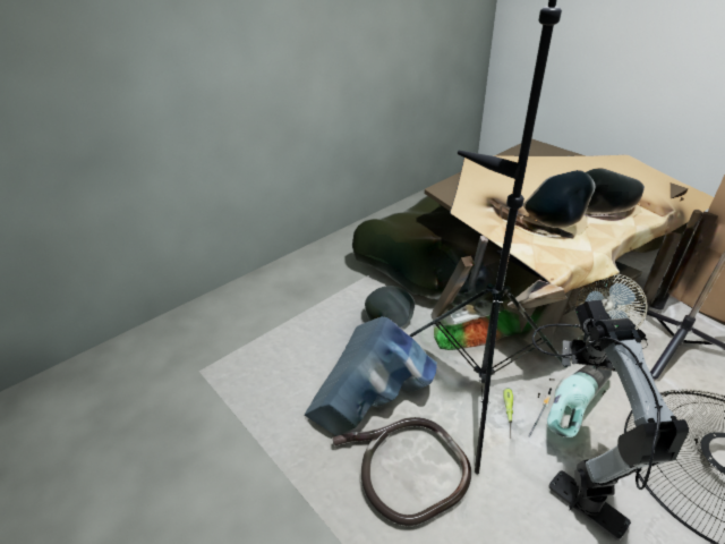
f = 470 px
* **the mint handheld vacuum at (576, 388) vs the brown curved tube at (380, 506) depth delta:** 0.23 m.
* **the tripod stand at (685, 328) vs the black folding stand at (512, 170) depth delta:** 0.54 m.
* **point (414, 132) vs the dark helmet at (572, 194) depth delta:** 1.10 m.
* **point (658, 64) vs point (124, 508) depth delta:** 0.81 m.
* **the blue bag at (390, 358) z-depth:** 1.52 m.
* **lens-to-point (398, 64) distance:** 2.27 m.
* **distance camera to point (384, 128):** 2.39 m.
